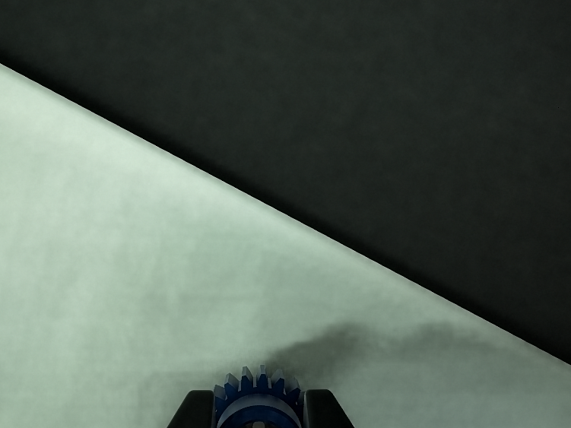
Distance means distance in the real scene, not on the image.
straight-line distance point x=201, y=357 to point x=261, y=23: 0.075 meters
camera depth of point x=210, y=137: 0.157 meters
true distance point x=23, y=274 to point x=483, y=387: 0.100 meters
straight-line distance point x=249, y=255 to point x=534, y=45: 0.081 meters
